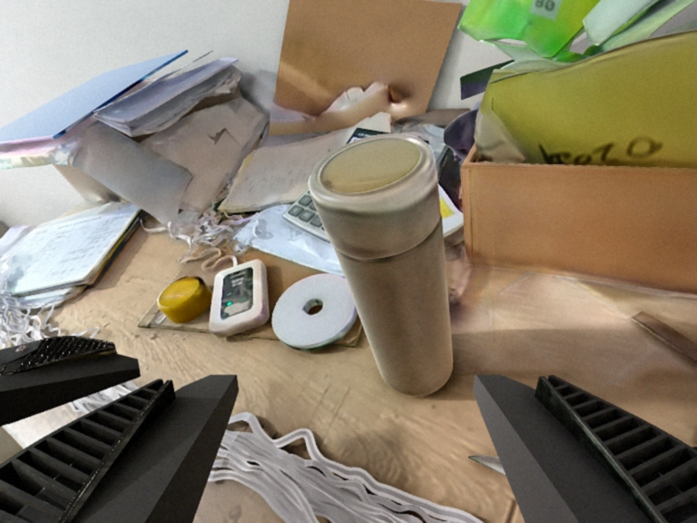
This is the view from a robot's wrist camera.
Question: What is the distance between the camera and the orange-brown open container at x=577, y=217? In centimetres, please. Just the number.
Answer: 27.1

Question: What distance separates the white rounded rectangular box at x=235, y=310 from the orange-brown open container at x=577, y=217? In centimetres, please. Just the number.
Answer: 32.7

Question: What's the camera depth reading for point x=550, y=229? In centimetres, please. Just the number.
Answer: 28.9

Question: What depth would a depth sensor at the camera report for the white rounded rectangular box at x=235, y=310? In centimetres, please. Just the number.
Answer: 36.4

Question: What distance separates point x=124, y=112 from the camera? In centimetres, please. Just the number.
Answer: 47.4

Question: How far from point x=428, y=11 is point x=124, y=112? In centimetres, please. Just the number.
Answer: 43.0

